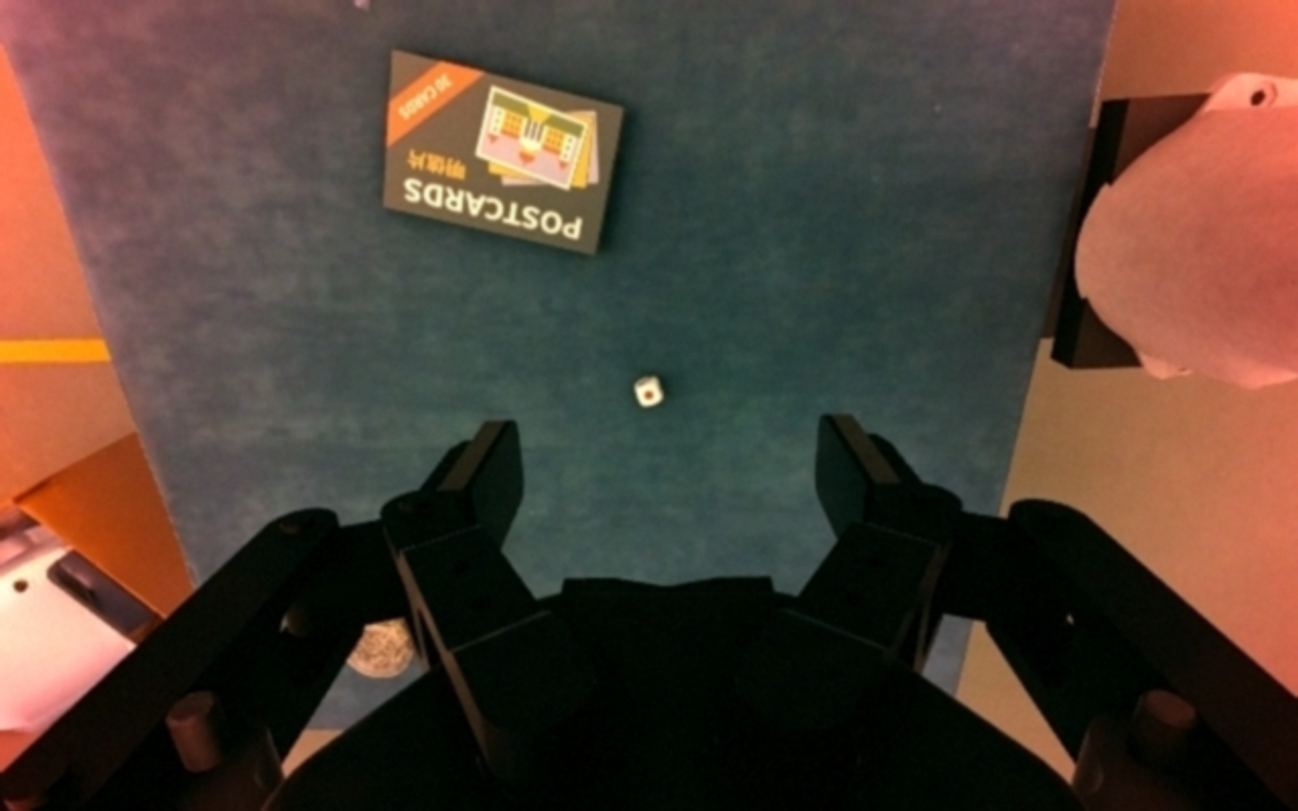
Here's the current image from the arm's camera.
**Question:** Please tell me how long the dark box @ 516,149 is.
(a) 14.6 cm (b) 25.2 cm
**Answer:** a

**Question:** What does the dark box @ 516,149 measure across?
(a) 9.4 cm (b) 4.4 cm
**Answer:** a

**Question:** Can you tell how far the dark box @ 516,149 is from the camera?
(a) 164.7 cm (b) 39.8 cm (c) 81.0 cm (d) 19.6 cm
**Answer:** b

